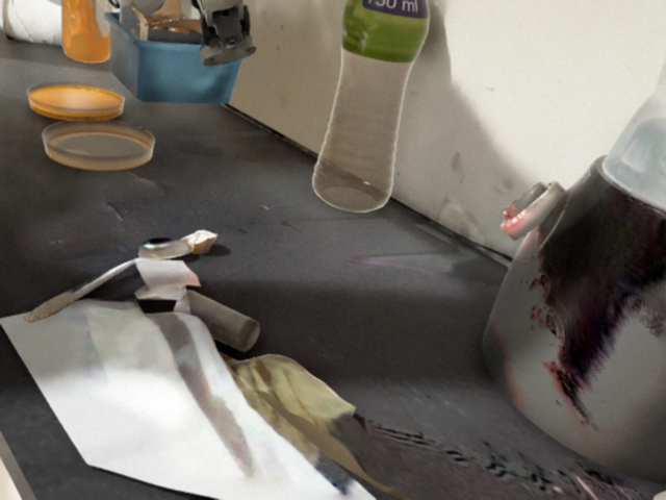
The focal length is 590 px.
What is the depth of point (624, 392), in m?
0.34
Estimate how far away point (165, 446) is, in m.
0.32
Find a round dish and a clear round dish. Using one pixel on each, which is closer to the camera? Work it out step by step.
Round dish: pixel (68, 100), depth ≈ 74.1 cm
Clear round dish: pixel (126, 152), depth ≈ 64.9 cm
Comparison: 64.9 < 74.1
Answer: clear round dish
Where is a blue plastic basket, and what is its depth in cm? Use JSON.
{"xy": [171, 76], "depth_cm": 65.1}
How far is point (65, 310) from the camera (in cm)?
39.7
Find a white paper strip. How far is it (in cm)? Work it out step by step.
Location: (159, 276)
Edge pixels: (142, 278), (198, 281)
Size in pixels = √((198 − 142)² + (281 − 278)²) = 56 px
Actual size ≈ 4.0 cm
Depth = focal length × actual size / size in pixels = 590 × 4.0 / 56 = 42.1 cm
